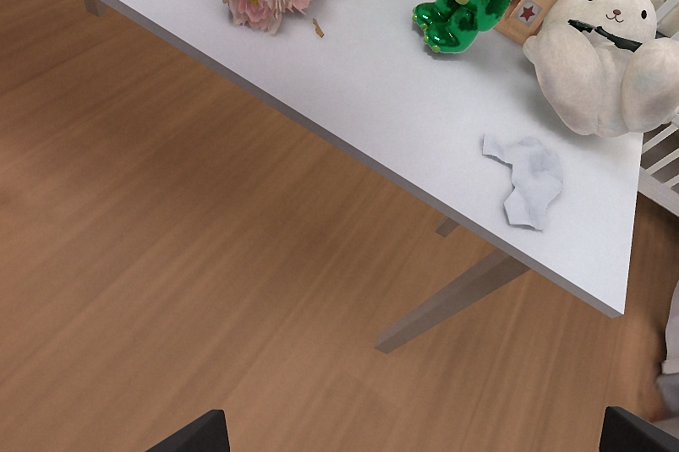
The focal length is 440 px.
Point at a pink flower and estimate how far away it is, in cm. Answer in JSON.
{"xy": [267, 9], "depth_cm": 52.1}
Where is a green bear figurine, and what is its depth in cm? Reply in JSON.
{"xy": [442, 21], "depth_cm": 61.8}
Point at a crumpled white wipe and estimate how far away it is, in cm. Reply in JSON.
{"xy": [544, 167], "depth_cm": 58.9}
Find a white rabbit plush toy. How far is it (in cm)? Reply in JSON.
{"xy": [613, 78], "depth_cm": 57.2}
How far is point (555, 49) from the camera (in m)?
0.537
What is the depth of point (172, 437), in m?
0.088
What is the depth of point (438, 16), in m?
0.616
